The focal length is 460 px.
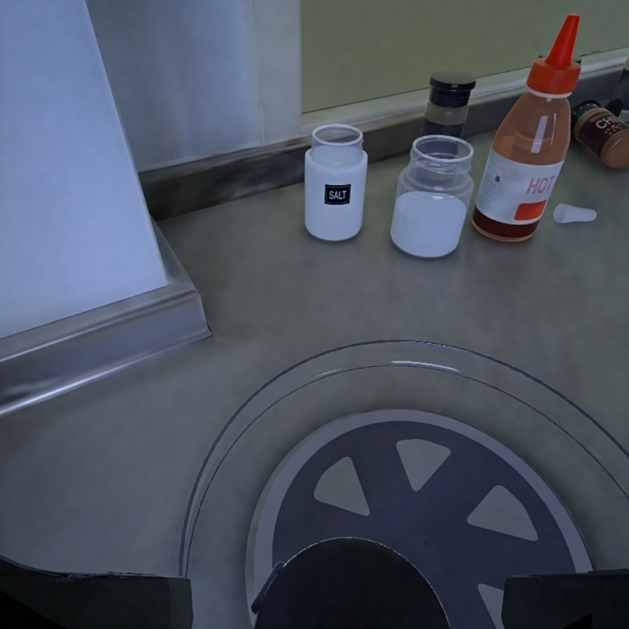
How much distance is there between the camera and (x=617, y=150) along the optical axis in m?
0.490

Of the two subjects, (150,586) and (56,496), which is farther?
(56,496)

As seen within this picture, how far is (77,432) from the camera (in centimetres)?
26.0

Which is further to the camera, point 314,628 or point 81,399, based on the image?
point 81,399

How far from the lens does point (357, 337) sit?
12.44 inches

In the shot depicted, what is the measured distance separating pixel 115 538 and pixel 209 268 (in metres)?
0.210

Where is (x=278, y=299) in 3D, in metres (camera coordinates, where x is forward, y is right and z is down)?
(0.344, -0.027, -0.011)

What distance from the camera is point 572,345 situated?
0.313 metres

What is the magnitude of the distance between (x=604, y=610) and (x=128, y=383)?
0.268 m

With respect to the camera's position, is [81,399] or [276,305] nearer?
[81,399]

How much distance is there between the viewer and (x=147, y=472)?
243 millimetres

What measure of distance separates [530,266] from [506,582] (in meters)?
0.320

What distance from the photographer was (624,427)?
0.874 ft

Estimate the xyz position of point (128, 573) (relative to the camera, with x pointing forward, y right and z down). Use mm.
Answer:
(76, -31, 43)

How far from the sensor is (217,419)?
267 mm

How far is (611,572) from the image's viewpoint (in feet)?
0.232

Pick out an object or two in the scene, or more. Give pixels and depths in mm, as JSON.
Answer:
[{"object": "red capped sauce bottle", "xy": [512, 162], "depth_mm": 356}, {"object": "spice jar", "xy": [613, 142], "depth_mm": 486}]

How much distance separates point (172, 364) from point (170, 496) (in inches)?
3.51
